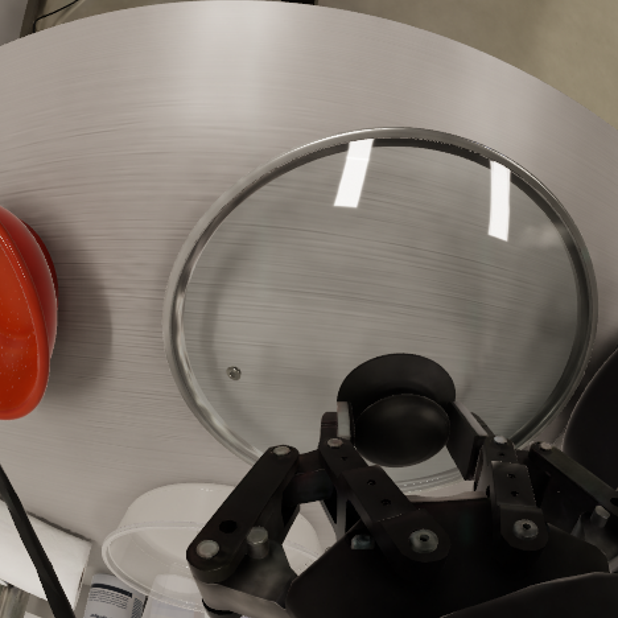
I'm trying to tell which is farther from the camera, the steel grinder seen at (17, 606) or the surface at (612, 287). the steel grinder seen at (17, 606)
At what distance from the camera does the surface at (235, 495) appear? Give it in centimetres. 8.6 cm
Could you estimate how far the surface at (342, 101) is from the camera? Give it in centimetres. 17.5 cm
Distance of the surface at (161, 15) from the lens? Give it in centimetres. 14.5 cm
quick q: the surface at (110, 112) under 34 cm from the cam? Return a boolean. true
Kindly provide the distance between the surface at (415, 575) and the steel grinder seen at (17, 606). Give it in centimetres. 67.2 cm
